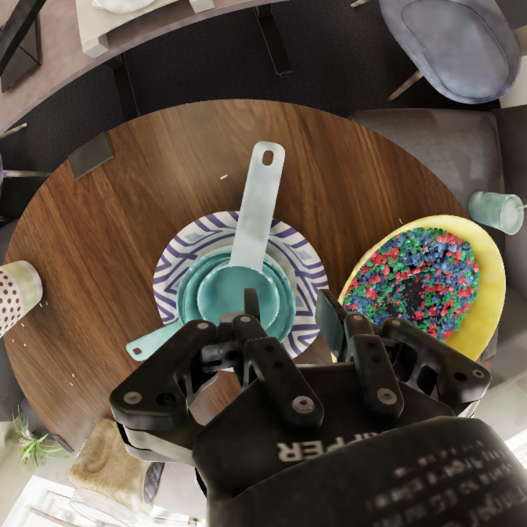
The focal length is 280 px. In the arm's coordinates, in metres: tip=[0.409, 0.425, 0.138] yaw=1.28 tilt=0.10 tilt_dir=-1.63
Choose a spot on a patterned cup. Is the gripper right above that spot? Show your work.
Patterned cup: at (0, 293)
Going straight down, the gripper lands at: (281, 271)
Gap right in the image ≈ -0.277 m
Gap up in the image ≈ -0.021 m
Image right, in the arm's axes = (cos(yaw), sin(yaw)) = (cos(1.28), sin(1.28)) = (0.287, 0.958)
Image up, in the arm's axes = (-sin(yaw), cos(yaw)) = (-0.958, 0.287)
Move = gap right * image right + gap up * image up = -0.277 * (0.287, 0.958) + (-0.021) * (-0.958, 0.287) = (-0.059, -0.271) m
Goal = tip + move = (0.409, 0.425) + (-0.059, -0.271) = (0.350, 0.154) m
Distance to move = sqrt((-0.059)^2 + (-0.271)^2) = 0.277 m
Lined up (within 0.02 m)? 0.277 >= 0.02, so no
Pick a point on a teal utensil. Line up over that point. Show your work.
Teal utensil: at (254, 225)
Going straight down, the gripper lands at: (281, 271)
Gap right in the image ≈ -0.021 m
Gap up in the image ≈ 0.042 m
Image right, in the arm's axes = (cos(yaw), sin(yaw)) = (cos(1.28), sin(1.28)) = (0.287, 0.958)
Image up, in the arm's axes = (-sin(yaw), cos(yaw)) = (-0.958, 0.287)
Move = gap right * image right + gap up * image up = -0.021 * (0.287, 0.958) + 0.042 * (-0.958, 0.287) = (-0.046, -0.008) m
Goal = tip + move = (0.409, 0.425) + (-0.046, -0.008) = (0.363, 0.417) m
Distance to move = sqrt((-0.046)^2 + (-0.008)^2) = 0.047 m
Lined up before the move (within 0.02 m)? 0.047 >= 0.02, so no
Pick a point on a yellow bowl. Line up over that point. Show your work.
Yellow bowl: at (491, 290)
Going straight down, the gripper lands at: (281, 271)
Gap right in the image ≈ 0.201 m
Gap up in the image ≈ 0.001 m
Image right, in the arm's axes = (cos(yaw), sin(yaw)) = (cos(1.28), sin(1.28)) = (0.287, 0.958)
Image up, in the arm's axes = (-sin(yaw), cos(yaw)) = (-0.958, 0.287)
Move = gap right * image right + gap up * image up = 0.201 * (0.287, 0.958) + 0.001 * (-0.958, 0.287) = (0.057, 0.193) m
Goal = tip + move = (0.409, 0.425) + (0.057, 0.193) = (0.466, 0.618) m
Distance to move = sqrt(0.057^2 + 0.193^2) = 0.201 m
Lined up before the move (within 0.02 m)? 0.201 >= 0.02, so no
